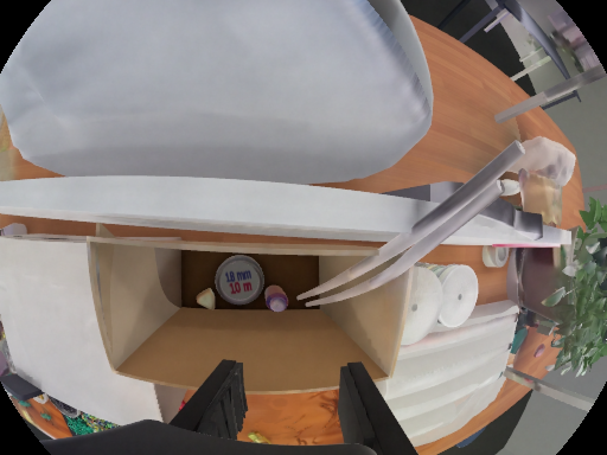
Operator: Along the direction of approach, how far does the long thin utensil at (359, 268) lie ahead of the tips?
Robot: approx. 2 in
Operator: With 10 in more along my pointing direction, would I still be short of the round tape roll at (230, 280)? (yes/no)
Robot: no
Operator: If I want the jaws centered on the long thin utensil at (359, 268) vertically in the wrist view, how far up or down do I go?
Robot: up: 2 in
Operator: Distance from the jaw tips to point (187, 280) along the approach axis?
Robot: approx. 7 in
